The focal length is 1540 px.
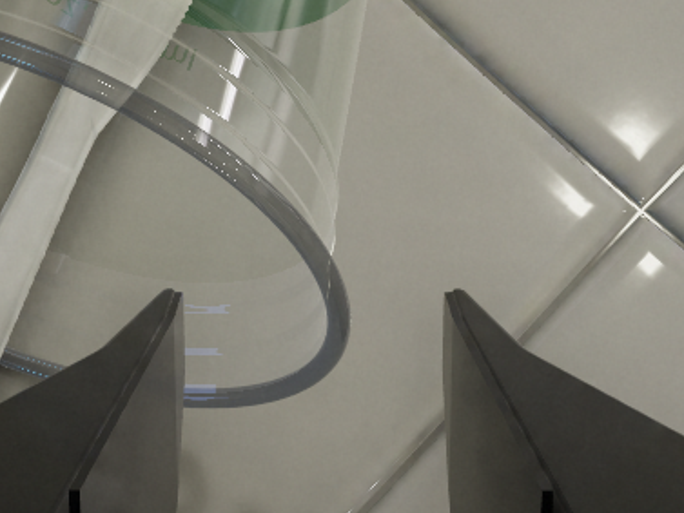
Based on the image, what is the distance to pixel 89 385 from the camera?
0.165 metres

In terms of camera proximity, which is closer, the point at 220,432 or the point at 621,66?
the point at 220,432

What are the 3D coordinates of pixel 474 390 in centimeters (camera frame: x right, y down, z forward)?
(1.5, 1.5, 17.6)

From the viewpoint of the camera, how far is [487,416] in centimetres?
16.7

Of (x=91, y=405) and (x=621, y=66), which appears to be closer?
(x=91, y=405)

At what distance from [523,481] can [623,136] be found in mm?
142

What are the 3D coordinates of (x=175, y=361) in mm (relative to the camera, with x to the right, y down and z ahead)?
(-21, 13, 194)

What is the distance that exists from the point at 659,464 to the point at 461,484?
0.047m

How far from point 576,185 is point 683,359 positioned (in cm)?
3.6

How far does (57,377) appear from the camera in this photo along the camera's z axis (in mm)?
167

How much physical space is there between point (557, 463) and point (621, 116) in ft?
0.480

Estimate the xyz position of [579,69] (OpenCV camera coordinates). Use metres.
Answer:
(0.043, -0.034, 0.281)

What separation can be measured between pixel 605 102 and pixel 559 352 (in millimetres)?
48

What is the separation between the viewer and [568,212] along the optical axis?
273mm

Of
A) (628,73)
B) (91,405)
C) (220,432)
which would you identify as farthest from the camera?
(628,73)

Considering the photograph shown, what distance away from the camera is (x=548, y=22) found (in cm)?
28.3

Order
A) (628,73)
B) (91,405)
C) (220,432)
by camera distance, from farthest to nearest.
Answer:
(628,73) → (220,432) → (91,405)

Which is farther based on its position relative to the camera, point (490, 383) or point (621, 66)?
point (621, 66)

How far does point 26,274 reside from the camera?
0.248 m

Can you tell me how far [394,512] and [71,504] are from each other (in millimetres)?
123

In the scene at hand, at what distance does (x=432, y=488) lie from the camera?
257 millimetres

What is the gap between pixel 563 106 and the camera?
27.9 cm

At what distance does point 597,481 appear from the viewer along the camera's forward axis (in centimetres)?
13.9
